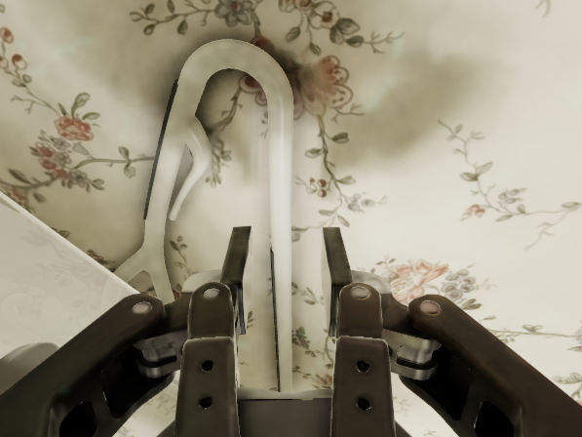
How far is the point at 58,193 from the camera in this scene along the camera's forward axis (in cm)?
20.3

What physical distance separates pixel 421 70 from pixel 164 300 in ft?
0.644

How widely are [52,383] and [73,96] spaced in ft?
0.389

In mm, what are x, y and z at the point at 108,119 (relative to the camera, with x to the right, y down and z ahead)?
(-77, -42, 169)

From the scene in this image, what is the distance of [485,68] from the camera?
0.135m

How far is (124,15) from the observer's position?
139mm

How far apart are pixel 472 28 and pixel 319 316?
168mm

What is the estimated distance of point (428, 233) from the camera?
0.610 feet

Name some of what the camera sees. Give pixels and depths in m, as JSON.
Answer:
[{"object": "clothing hanger", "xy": [189, 95], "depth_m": 0.157}]

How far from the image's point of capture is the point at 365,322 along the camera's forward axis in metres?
0.105

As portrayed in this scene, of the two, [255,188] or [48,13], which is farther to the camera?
[255,188]

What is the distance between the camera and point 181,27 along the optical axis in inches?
5.74

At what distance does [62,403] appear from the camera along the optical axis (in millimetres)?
87

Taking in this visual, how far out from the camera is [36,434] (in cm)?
7.7

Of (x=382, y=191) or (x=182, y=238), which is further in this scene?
(x=182, y=238)

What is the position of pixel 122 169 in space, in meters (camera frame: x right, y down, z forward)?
(-0.080, -0.023, 0.192)

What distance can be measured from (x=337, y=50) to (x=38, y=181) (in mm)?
157
